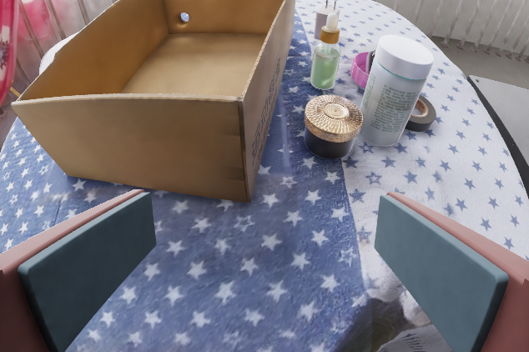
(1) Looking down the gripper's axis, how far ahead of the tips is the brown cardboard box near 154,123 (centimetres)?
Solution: 7.0 cm in the pointing direction.
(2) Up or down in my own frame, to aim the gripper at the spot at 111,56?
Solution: In the gripper's frame, the vertical direction toward the spot at 111,56 is up.
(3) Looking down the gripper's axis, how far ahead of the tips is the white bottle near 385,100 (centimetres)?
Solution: 13.4 cm in the pointing direction.
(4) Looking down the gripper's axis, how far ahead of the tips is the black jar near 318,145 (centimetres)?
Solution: 15.1 cm in the pointing direction.
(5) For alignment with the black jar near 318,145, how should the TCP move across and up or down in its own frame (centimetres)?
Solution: Move 4.3 cm to the right and 1.6 cm up.
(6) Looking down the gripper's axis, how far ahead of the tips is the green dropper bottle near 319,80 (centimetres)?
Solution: 22.4 cm in the pointing direction.
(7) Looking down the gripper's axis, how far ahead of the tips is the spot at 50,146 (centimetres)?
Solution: 10.8 cm in the pointing direction.
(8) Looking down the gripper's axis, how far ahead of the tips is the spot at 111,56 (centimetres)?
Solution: 20.9 cm in the pointing direction.
